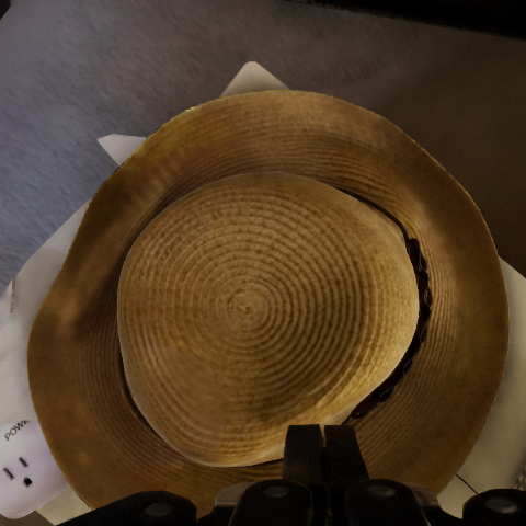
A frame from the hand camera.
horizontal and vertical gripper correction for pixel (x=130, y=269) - Left by 4 in, up by 1 in
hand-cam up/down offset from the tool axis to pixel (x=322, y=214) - Up by 2 in
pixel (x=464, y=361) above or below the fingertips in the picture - Above
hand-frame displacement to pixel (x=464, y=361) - Right by 4 in, down by 2 in, forward by 13 in
